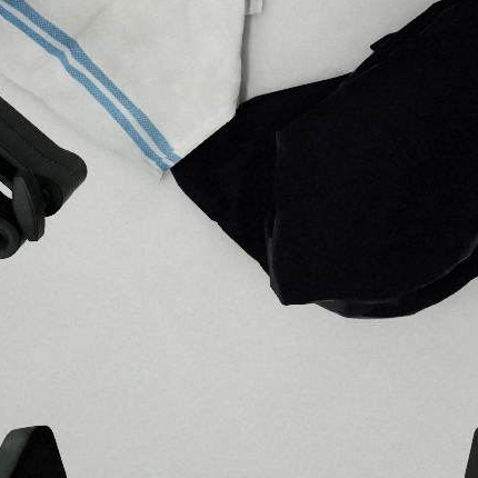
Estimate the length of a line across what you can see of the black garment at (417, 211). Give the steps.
Actual size ≈ 22.0 cm
Edges: (345, 74), (459, 290)
Apparent size = √((459 - 345)² + (290 - 74)²) = 244 px
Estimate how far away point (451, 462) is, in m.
0.74
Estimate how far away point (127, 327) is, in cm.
63.6
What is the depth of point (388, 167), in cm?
48.5
